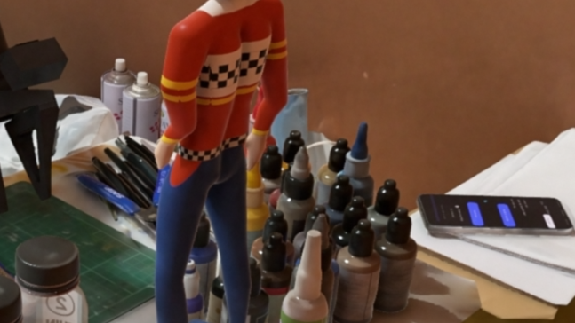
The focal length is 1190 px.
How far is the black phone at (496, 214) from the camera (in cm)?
133.4
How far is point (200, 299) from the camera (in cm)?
88.7
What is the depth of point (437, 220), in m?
1.343
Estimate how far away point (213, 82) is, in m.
0.680
